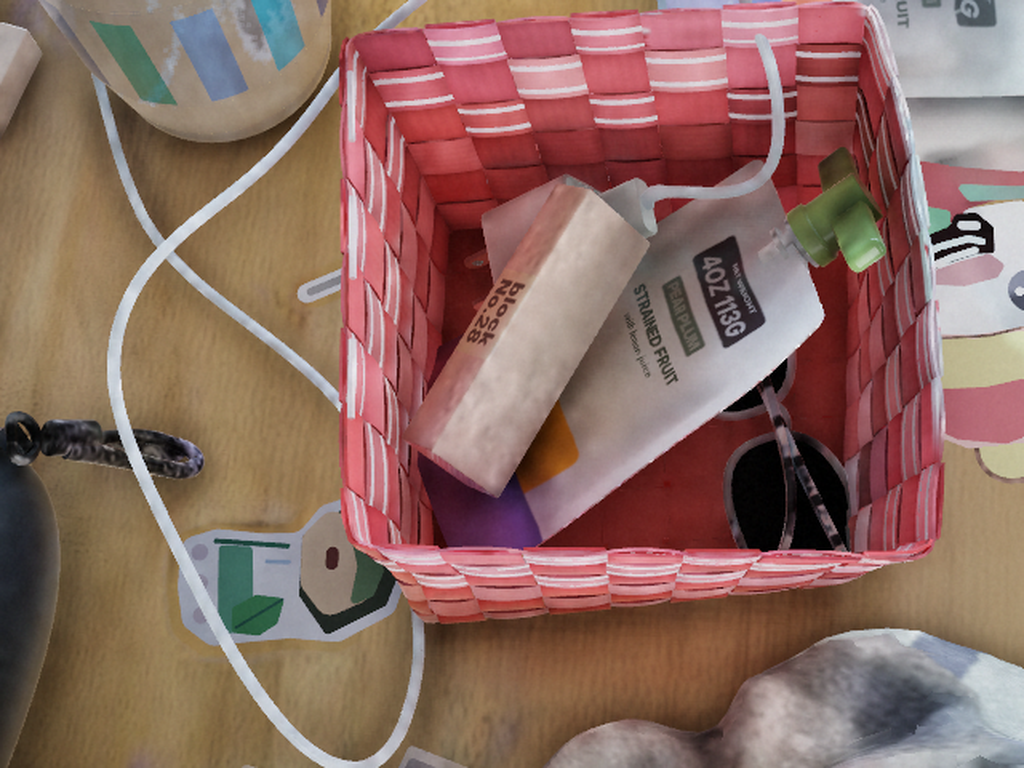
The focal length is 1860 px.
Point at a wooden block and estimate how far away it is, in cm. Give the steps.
Location: (506, 336)
Endpoints: (447, 471), (609, 206)
Size in pixels = sqrt((609 - 447)^2 + (471 - 206)^2) = 311 px
Real size: about 7.7 cm
Distance = focal length * real size / size in pixels = 1860 * 7.7 / 311 = 46.1 cm
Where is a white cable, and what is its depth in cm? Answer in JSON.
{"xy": [287, 732], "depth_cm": 42.8}
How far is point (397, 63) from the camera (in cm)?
45.2
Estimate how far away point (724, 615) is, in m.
0.477
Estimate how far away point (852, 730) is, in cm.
43.8
